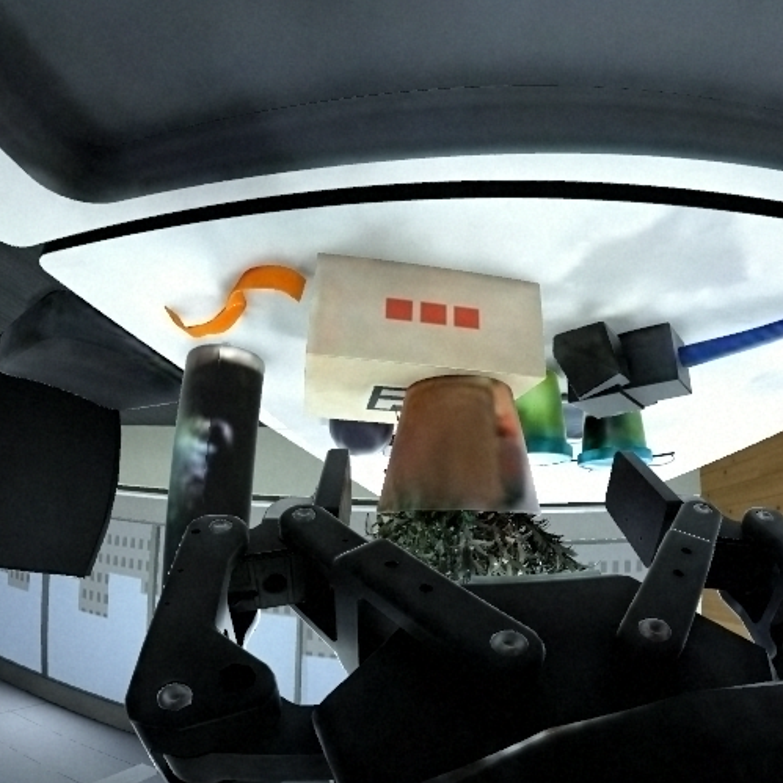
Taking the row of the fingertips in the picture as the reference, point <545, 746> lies below it.
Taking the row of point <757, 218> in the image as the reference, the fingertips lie below it.
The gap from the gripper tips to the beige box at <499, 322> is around 13 cm.
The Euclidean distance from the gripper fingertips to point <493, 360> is 11 cm.
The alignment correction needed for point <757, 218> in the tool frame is 16 cm to the right and 10 cm up.
